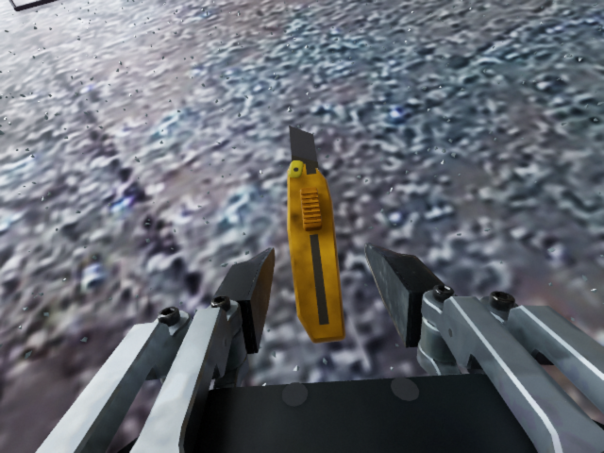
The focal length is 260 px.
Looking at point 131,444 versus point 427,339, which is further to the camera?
point 427,339

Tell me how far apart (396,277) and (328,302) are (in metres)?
0.042

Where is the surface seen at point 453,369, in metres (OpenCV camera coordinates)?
(0.040, 0.038, 0.068)

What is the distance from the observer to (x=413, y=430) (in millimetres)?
38

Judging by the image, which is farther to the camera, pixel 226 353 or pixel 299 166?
pixel 299 166

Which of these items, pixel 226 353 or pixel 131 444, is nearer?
pixel 131 444

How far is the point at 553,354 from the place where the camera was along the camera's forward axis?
0.047m

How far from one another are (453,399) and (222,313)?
4.8cm

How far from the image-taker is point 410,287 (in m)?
0.080

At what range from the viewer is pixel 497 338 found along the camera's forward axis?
0.047 meters

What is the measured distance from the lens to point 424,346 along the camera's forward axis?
0.073 m

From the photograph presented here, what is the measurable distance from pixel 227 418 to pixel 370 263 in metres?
0.095

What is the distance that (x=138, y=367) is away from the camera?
0.155ft

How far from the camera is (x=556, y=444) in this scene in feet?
0.101

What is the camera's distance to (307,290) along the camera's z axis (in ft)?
0.404

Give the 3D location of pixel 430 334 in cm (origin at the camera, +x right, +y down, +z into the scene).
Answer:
(3.5, 3.0, 7.0)

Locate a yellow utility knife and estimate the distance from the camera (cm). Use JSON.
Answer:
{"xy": [320, 256], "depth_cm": 13.0}

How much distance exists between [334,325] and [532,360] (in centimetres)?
8.0
